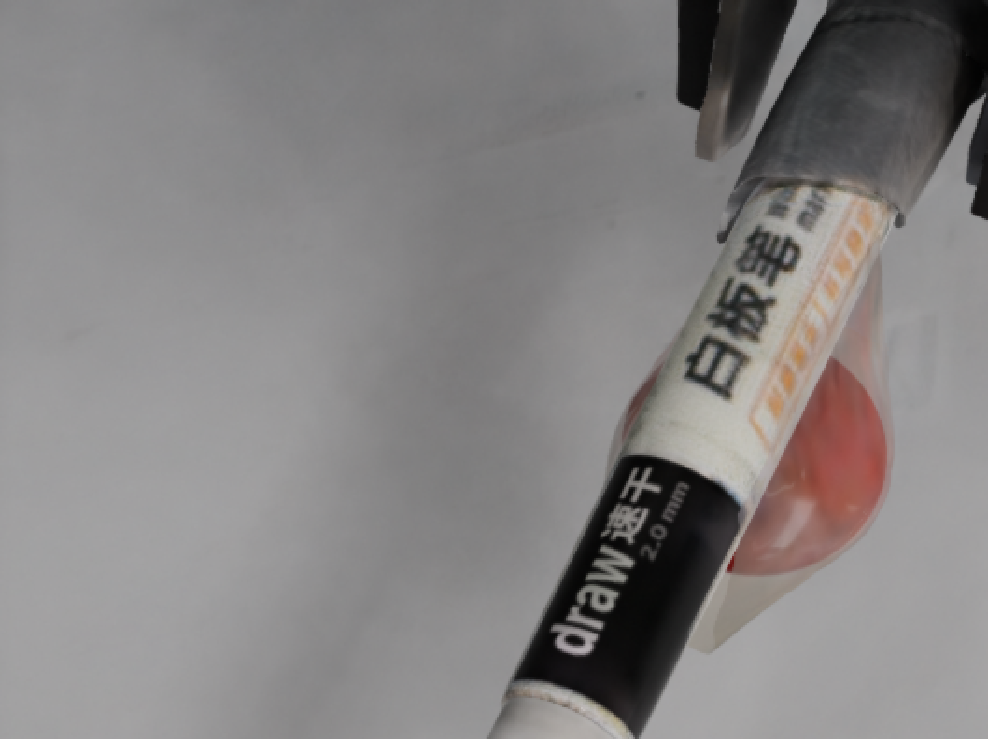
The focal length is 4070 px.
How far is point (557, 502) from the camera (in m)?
0.536
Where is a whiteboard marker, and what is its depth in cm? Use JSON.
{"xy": [811, 435], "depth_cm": 42.6}
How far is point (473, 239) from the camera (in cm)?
56.4
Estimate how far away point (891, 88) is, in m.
0.434
